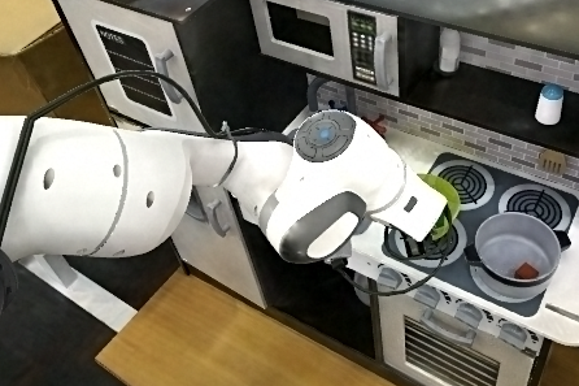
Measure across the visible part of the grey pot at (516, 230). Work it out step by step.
Physical size ~ 12.4 cm
Opposite edges: (476, 233), (554, 274)
Size in pixels = sqrt((554 - 476)**2 + (274 - 233)**2) = 88 px
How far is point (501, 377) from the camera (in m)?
1.03
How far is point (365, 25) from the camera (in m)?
0.86
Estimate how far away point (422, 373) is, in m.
1.20
